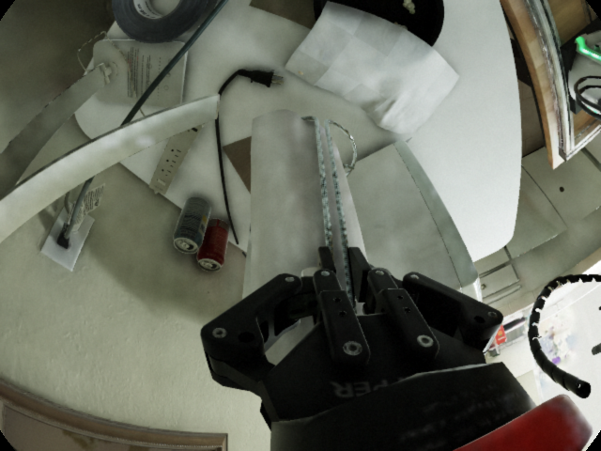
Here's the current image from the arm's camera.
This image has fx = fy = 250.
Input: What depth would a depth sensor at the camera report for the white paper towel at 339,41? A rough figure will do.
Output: Approx. 26 cm.
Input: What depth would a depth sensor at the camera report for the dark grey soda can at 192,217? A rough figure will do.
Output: Approx. 49 cm.
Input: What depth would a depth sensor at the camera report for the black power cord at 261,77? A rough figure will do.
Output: Approx. 33 cm.
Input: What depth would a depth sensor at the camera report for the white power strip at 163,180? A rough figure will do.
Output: Approx. 46 cm.
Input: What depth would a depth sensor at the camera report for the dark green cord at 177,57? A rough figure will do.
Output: Approx. 24 cm.
